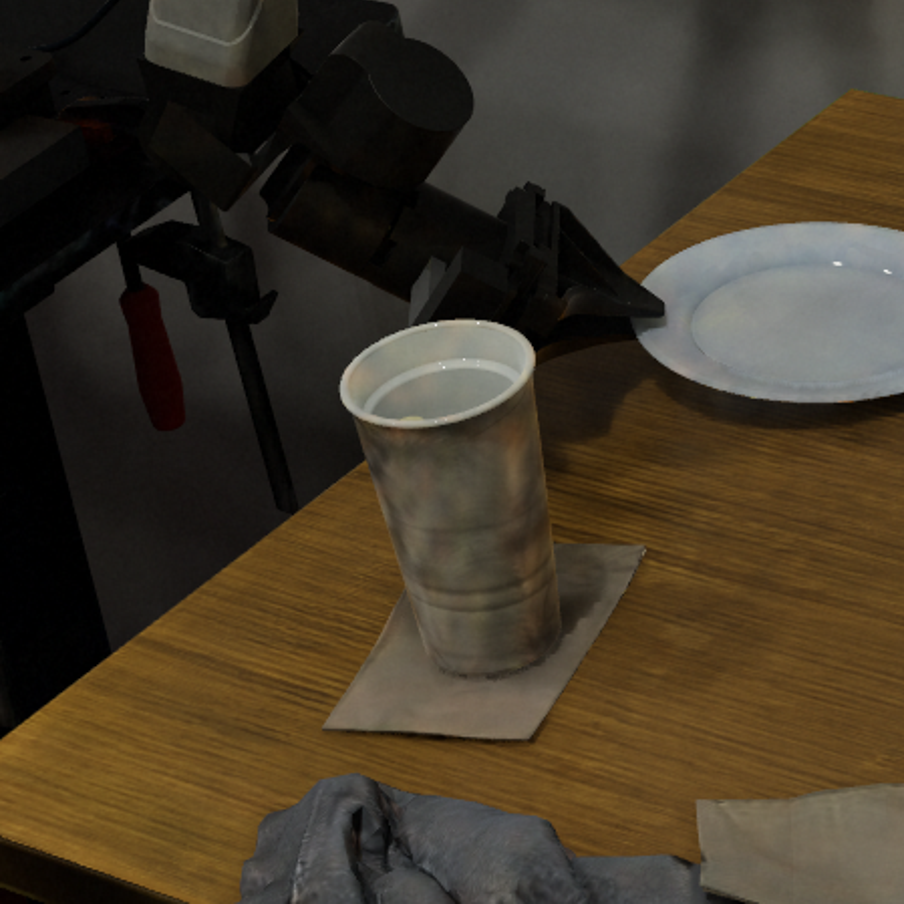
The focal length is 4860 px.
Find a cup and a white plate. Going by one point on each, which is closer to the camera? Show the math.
Cup: at (504, 580), depth ~ 221.5 cm
White plate: at (862, 325), depth ~ 246.1 cm
Compare the depths: 221.5 < 246.1
Closer to the camera: cup
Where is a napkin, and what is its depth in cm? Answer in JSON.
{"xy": [379, 695], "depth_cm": 224.5}
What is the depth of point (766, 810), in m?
2.111
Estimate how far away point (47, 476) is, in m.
2.597
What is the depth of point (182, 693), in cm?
227.6
